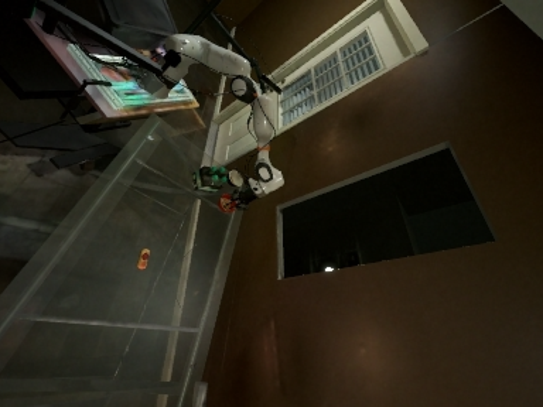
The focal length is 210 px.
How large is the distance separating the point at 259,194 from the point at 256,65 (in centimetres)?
90.0

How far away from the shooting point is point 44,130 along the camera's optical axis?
4.715 feet

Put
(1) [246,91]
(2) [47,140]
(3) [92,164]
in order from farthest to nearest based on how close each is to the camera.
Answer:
(3) [92,164] → (2) [47,140] → (1) [246,91]

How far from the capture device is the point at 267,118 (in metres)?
1.051

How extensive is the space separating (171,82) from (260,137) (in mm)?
544

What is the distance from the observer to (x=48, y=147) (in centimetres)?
142.6

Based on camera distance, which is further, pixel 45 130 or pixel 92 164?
pixel 92 164

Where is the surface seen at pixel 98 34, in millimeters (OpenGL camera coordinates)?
(-458, 455, -654)

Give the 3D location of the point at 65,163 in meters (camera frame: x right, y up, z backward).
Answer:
(-1.204, 0.238, -1.478)

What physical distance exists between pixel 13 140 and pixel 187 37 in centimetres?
108.7

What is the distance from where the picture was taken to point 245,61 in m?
1.016

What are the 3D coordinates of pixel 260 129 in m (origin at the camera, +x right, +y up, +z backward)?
(-0.045, 0.366, -1.068)

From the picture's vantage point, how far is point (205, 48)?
1.074 m

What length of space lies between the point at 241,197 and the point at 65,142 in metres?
1.139

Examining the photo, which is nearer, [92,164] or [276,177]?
[276,177]

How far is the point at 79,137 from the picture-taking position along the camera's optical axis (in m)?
1.549

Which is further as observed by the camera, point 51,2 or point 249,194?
point 249,194

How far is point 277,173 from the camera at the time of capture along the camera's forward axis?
1.167 meters

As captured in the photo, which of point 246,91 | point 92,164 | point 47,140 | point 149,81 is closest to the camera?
point 246,91

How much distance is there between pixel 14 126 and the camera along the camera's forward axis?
135.6cm

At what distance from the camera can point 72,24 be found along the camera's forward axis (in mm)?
629

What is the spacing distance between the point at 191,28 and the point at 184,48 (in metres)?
0.466

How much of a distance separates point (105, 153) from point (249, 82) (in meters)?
1.236
